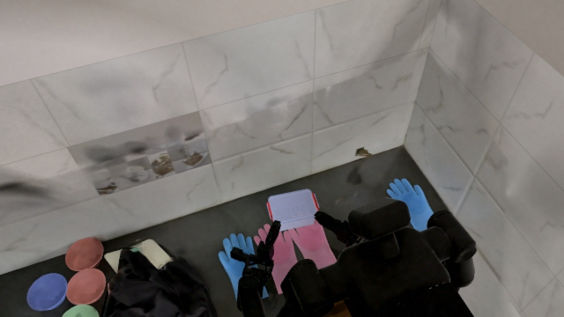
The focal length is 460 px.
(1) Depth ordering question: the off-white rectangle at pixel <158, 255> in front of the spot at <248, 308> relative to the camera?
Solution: No.
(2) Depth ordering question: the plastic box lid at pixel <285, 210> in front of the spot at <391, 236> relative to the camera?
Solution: No.
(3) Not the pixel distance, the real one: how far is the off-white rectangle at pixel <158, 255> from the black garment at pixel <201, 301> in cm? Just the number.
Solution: 29
